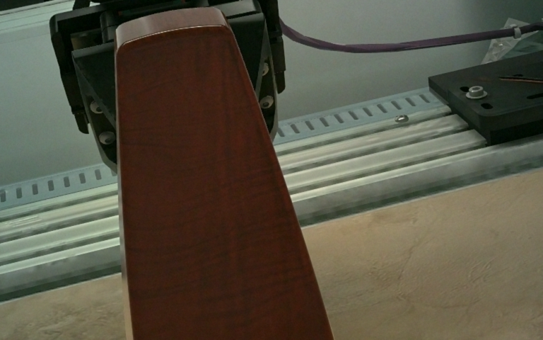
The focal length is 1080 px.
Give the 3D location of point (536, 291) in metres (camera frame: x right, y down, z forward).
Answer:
(0.132, 0.060, 0.538)

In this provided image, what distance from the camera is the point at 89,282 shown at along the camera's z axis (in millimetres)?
611

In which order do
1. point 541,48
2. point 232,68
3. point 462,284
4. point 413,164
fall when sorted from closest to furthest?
point 232,68
point 462,284
point 413,164
point 541,48

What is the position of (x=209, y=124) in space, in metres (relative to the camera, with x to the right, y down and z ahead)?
(-0.020, -0.015, 0.355)

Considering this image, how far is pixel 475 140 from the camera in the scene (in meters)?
0.710

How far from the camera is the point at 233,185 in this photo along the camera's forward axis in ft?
1.184

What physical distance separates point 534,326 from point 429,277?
7.0 cm

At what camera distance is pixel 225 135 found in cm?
35.7

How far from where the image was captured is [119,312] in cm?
57.8

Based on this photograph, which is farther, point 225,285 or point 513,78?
point 513,78

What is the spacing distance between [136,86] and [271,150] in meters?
0.050

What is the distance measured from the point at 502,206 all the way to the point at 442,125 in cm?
13.0

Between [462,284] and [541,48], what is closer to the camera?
[462,284]

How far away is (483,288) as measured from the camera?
547mm

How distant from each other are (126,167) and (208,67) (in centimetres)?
4.3

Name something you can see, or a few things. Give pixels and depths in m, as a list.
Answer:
- brown wooden metronome [191,279]: 0.366 m

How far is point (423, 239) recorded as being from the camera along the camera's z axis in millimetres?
600

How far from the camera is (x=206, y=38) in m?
0.349
